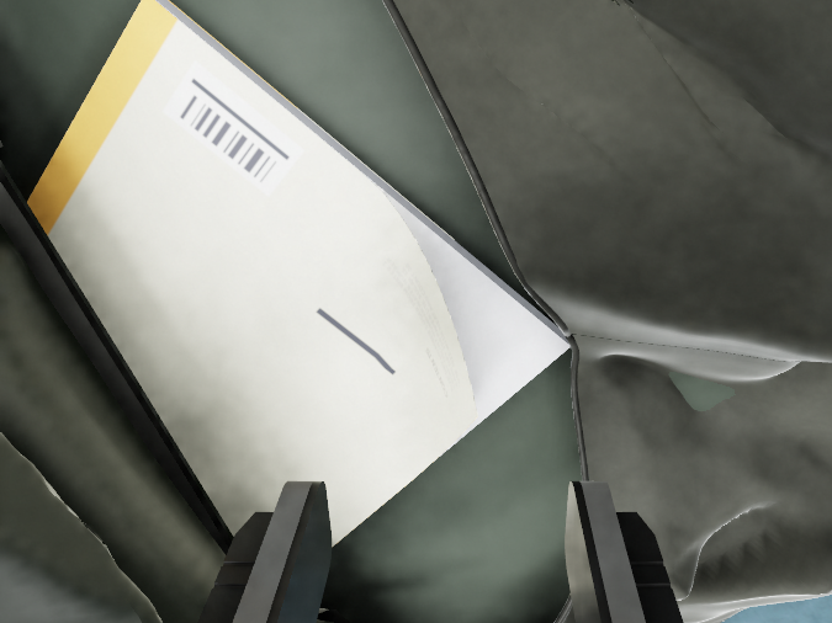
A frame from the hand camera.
The gap from the gripper tips to the spot at 754,84 is around 9.7 cm.
